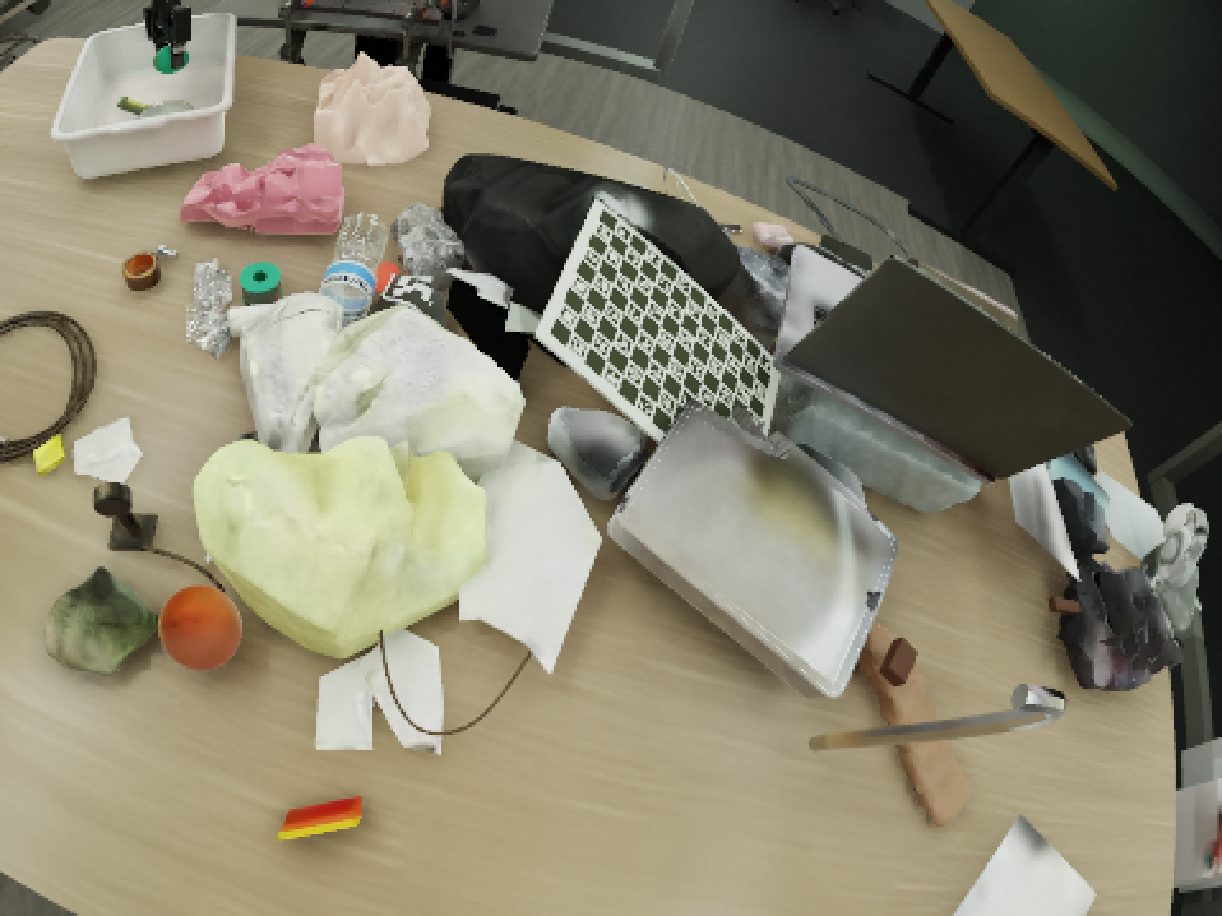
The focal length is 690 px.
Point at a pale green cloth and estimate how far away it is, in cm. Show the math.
Position in the image: (447, 381)
Edge pixels: (313, 369), (522, 411)
Span in the image = √((522 - 313)² + (411 - 369)²) = 213 px
Real span ≈ 20.8 cm
Depth = focal length · real span / span in the image = 690 · 20.8 / 213 = 67.4 cm
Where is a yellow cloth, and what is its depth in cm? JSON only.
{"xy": [289, 526], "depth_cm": 48.2}
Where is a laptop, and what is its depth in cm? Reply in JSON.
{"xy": [883, 338], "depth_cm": 59.1}
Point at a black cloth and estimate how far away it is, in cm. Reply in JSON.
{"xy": [503, 241], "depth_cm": 72.6}
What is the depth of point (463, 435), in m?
0.621
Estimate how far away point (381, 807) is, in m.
0.547
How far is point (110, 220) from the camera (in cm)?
76.6
